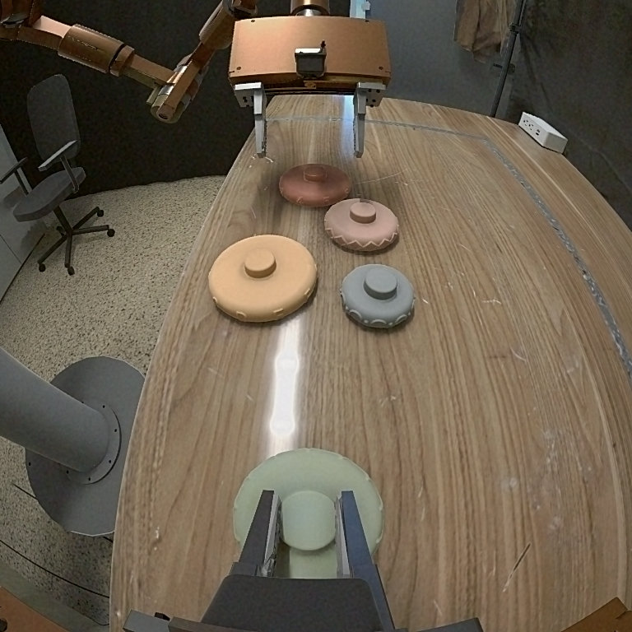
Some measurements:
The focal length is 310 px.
Measured point to point, the white power outlet box at (545, 141) and the pink ring at (362, 226) are 652 millimetres apart.
The pink ring at (362, 226) has a depth from the camera of 286 millimetres.
The distance from the camera to pixel (87, 409) is 612 millimetres.
